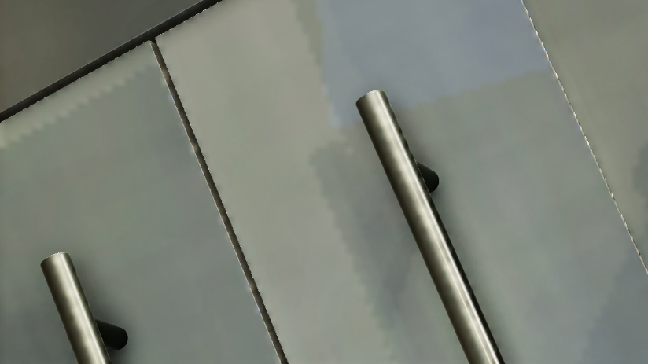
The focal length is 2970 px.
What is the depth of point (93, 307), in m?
1.16
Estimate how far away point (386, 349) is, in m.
1.12
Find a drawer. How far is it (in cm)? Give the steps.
Pixel: (491, 214)
Opposite edges: (248, 267), (575, 115)
Size in pixels = √((575 − 248)² + (267 − 115)²) = 361 px
Real size ≈ 14.0 cm
Distance from the camera = focal length × real size ÷ size in pixels = 2970 × 14.0 ÷ 361 = 115.2 cm
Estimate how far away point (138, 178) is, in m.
1.17
